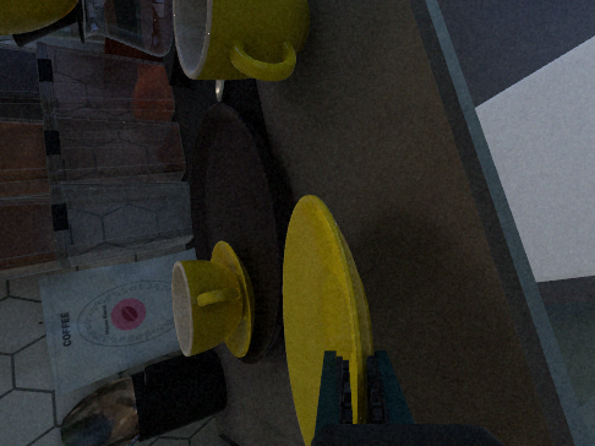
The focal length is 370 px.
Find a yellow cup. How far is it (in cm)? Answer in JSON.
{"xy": [213, 311], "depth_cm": 35.2}
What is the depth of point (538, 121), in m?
0.353
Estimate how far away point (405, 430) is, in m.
0.046
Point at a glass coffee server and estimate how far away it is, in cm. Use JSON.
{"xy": [147, 18], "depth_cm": 45.0}
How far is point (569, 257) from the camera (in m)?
0.341
